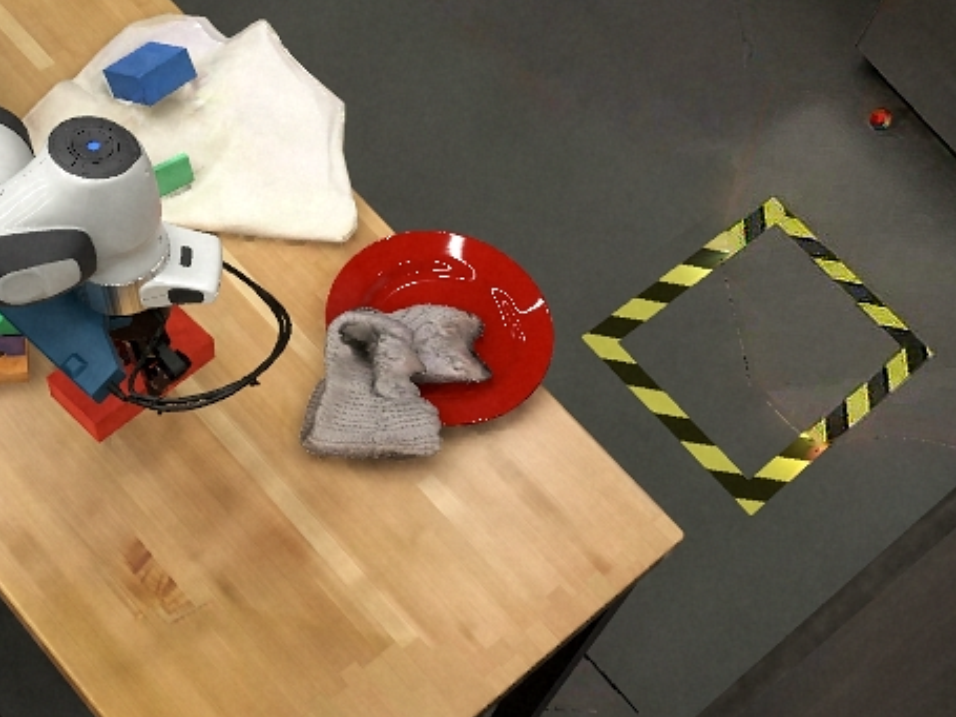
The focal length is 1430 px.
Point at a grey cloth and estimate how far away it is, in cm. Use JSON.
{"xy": [341, 415], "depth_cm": 151.7}
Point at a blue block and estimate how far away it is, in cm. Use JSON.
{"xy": [156, 76], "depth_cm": 164.0}
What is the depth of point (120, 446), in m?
1.482
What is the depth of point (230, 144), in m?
1.685
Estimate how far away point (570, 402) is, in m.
2.801
